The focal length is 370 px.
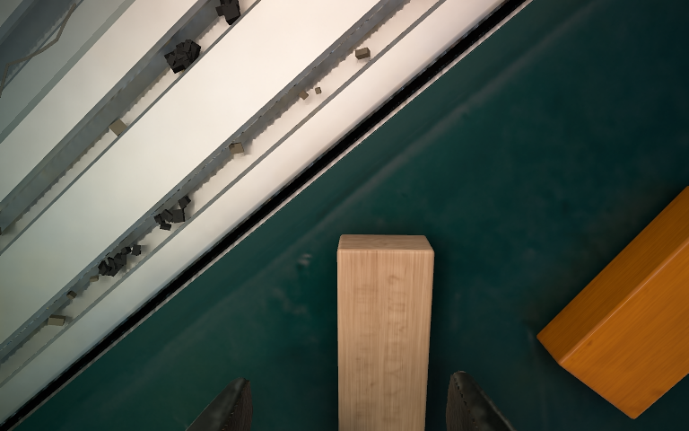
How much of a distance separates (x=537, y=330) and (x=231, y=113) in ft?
0.359

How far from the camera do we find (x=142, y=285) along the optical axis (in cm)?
11.5

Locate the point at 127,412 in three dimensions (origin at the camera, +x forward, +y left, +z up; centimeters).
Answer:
(12.7, 7.4, -6.7)

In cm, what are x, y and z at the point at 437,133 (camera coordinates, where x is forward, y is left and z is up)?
(10.0, -2.5, 2.2)

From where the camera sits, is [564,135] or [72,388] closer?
[564,135]

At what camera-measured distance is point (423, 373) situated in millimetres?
101

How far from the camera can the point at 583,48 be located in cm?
9.4

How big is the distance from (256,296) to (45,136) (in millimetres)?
75

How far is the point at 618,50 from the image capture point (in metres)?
0.094

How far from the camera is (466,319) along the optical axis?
0.113 m

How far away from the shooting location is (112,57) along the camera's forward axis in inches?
3.91

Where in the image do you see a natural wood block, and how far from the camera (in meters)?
(368, 307), 0.097 meters

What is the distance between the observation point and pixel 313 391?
0.121 meters

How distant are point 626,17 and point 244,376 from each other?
0.147 meters

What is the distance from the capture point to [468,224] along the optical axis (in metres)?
0.106

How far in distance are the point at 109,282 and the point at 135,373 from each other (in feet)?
0.102

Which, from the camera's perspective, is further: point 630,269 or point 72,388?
point 72,388
